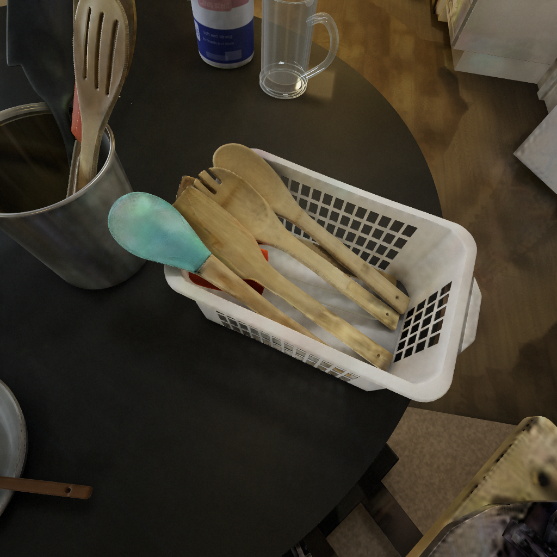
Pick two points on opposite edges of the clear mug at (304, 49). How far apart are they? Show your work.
True size: about 12.8 cm
Opposite edges: (261, 48), (337, 50)
Size in the image = sqrt((337 - 261)^2 + (50 - 48)^2) = 76 px
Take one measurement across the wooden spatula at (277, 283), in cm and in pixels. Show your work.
True size: about 27.1 cm
Opposite edges: (178, 196), (367, 361)
Size in the image = sqrt((367 - 178)^2 + (361 - 196)^2) = 251 px
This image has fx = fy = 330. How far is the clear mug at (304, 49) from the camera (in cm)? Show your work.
Depth = focal length * true size / size in the image = 330 * 12.8 / 76 = 55.6 cm
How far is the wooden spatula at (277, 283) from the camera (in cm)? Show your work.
Depth = focal length * true size / size in the image = 330 * 27.1 / 251 = 35.6 cm
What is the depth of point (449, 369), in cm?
28.3
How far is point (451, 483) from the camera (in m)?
1.012
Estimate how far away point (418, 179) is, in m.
0.539
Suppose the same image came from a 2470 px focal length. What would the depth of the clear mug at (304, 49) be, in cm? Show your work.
Depth = focal length * true size / size in the image = 2470 * 12.8 / 76 = 416.0 cm
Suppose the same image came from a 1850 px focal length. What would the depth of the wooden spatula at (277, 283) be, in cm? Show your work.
Depth = focal length * true size / size in the image = 1850 * 27.1 / 251 = 199.7 cm
